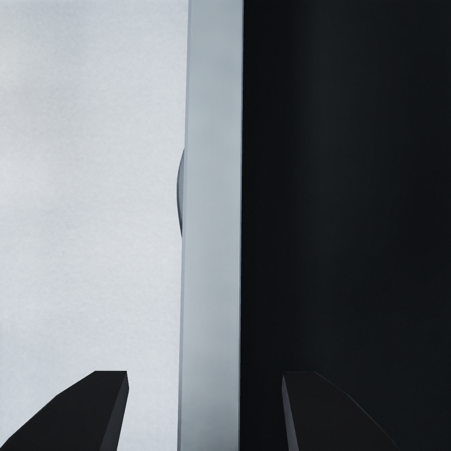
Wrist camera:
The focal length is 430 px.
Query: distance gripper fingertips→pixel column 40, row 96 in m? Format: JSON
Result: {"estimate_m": 0.179}
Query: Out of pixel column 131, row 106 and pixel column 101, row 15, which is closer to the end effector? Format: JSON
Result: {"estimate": "pixel column 131, row 106"}
